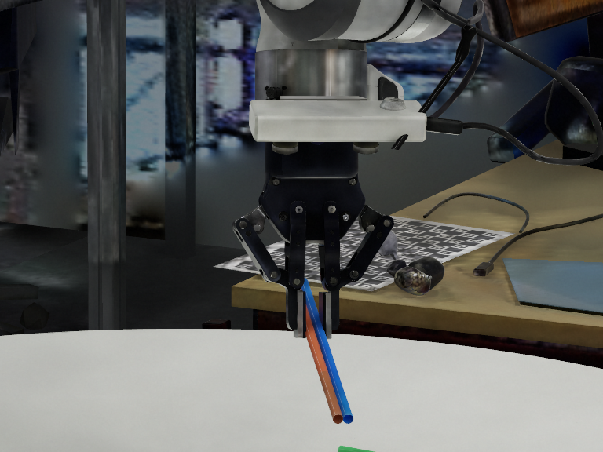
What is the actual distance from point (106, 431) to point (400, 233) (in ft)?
2.916

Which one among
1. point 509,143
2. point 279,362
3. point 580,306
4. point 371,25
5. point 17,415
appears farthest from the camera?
point 509,143

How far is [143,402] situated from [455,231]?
0.827 meters

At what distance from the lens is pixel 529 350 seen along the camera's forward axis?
10.655 ft

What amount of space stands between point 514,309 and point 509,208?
54.0 cm

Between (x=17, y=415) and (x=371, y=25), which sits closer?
(x=371, y=25)

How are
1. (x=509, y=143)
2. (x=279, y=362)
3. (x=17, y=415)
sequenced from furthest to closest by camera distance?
(x=509, y=143) > (x=279, y=362) > (x=17, y=415)

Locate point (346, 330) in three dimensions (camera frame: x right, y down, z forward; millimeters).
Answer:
(48, 112, 3338)

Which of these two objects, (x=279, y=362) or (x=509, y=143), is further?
(x=509, y=143)

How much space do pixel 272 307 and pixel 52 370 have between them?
0.405 m

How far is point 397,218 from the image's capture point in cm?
371.3

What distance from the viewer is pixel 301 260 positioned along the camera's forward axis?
247.2 cm

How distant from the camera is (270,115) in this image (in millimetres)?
2383

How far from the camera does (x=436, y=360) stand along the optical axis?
3.066m

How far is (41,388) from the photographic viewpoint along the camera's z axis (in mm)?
2952

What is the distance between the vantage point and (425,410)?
9.484 feet

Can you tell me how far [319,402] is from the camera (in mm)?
2914

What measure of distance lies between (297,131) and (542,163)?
5.680 ft

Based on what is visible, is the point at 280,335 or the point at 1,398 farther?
the point at 280,335

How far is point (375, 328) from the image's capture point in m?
3.322

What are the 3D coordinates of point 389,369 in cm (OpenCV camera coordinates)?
(8.5, 13.9, 303.2)

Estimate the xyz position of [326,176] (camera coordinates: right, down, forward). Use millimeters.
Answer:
(19, -39, 2457)

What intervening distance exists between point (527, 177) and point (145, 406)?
47.34 inches
